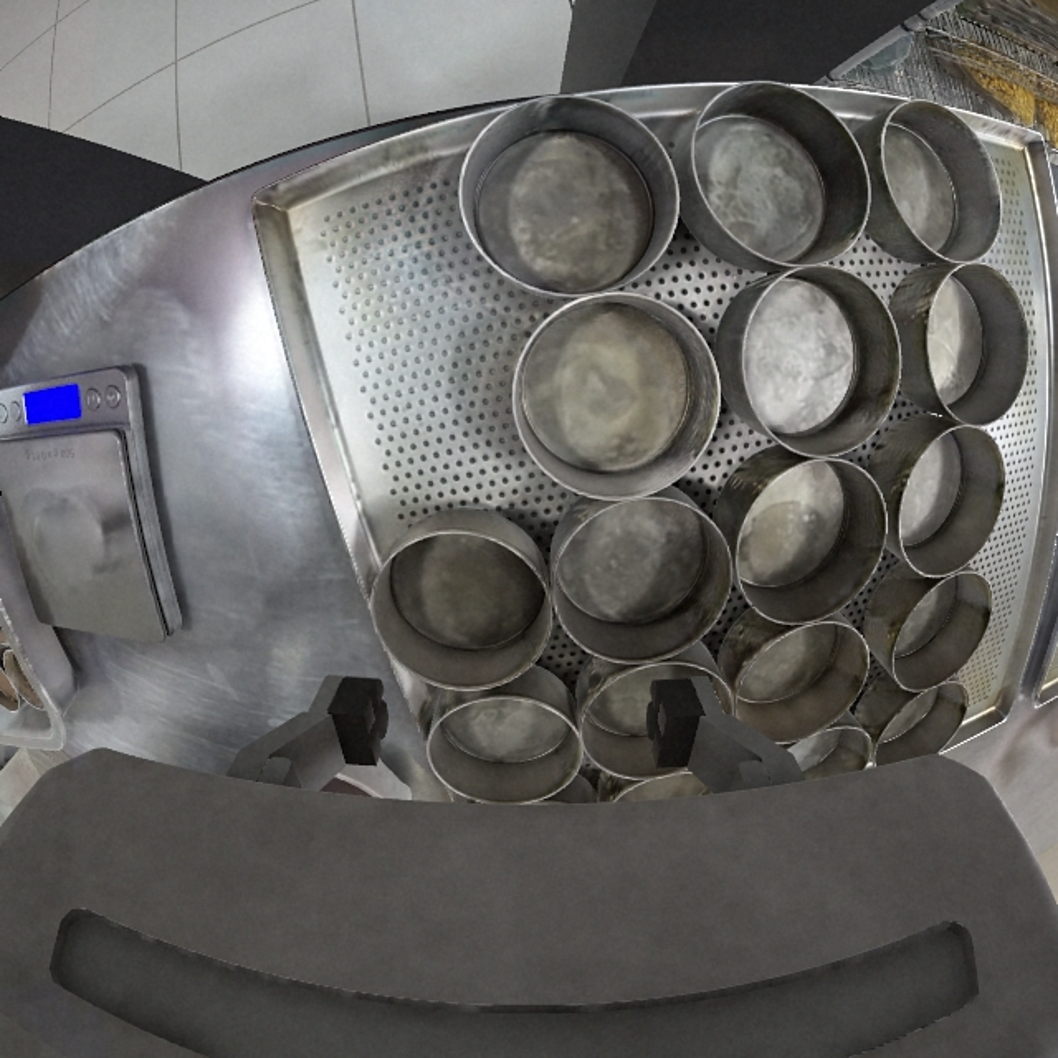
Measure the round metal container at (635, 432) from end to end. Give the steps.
True span ~ 6.6 cm
Opposite edges: (542, 469), (689, 322)
Span in pixels = sqrt((689 - 542)**2 + (469 - 322)**2) = 208 px
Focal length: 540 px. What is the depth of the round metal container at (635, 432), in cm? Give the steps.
Distance = focal length * true span / span in pixels = 540 * 6.6 / 208 = 17.1 cm
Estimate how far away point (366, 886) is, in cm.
6.7
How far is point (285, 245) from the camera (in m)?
0.16
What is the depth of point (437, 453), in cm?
19.2
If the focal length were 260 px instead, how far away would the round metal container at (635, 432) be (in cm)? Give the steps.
Distance = focal length * true span / span in pixels = 260 * 6.6 / 208 = 8.2 cm
